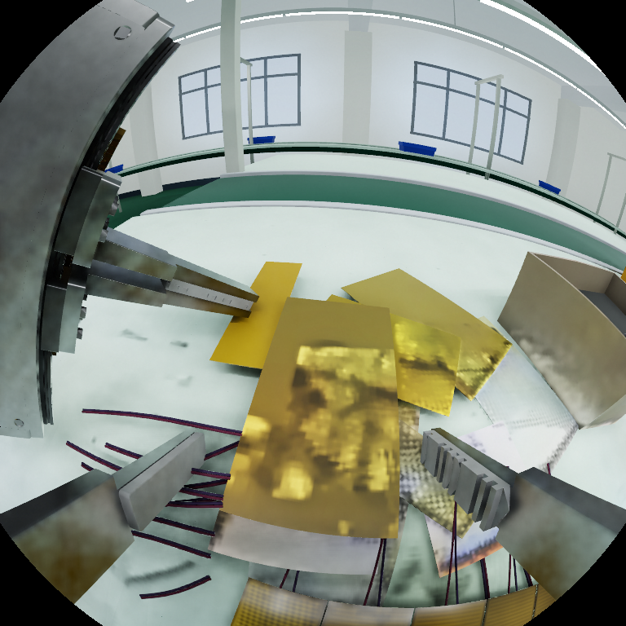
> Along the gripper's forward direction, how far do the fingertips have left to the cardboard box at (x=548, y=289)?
About 0.018 m.
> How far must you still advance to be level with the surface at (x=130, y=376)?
About 0.031 m, forward only.
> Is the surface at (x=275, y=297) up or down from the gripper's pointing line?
Move up.
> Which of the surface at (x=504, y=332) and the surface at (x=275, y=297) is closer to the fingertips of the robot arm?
Go with the surface at (x=275, y=297).
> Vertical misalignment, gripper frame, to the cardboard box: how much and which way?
Jog 0.061 m up.
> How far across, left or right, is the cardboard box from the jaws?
That's 0.128 m right.
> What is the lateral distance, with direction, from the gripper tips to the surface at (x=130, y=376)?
Approximately 0.096 m left.
